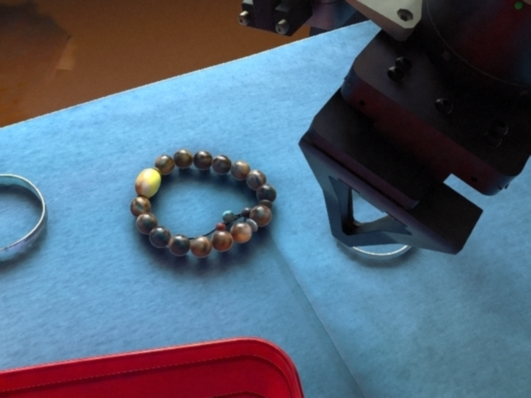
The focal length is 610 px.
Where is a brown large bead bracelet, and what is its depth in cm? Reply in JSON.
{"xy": [244, 230], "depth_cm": 31.0}
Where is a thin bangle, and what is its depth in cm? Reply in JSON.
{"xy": [399, 253], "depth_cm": 31.6}
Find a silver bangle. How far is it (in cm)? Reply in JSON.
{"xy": [34, 235], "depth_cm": 30.9}
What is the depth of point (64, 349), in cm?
28.1
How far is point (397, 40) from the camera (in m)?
0.21
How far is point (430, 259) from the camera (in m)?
0.32
